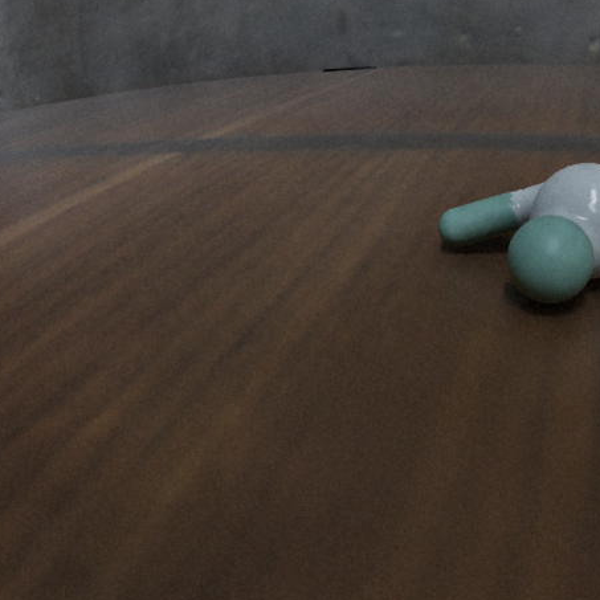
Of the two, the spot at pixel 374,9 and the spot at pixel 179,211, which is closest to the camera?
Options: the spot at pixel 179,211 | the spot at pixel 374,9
the spot at pixel 179,211
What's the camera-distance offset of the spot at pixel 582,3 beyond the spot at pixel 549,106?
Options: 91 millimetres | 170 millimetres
91 millimetres
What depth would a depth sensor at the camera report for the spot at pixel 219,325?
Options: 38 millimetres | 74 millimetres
74 millimetres
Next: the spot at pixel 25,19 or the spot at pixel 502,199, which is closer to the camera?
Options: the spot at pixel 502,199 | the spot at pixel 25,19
the spot at pixel 502,199
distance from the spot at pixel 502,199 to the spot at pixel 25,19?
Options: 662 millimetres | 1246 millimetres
662 millimetres
